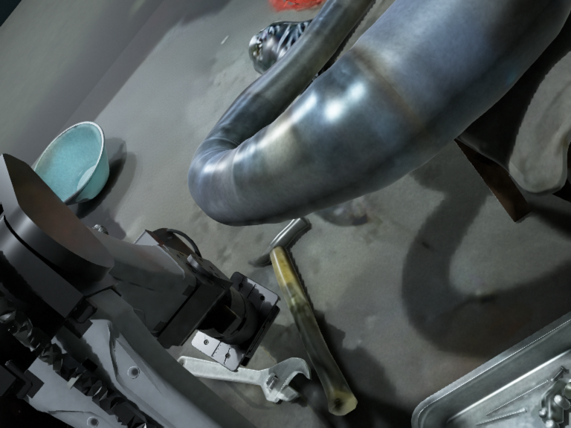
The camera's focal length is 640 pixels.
[INFO] the hammer located at 330,373 depth estimate: 776 mm
[INFO] the turquoise container located at 64,169 depth: 1596 mm
[INFO] the adjustable wrench located at 284,370 distance from viewpoint: 840 mm
[INFO] distance camera to the surface at 254,90: 592 mm
[INFO] measured depth of the surface at 221,169: 487 mm
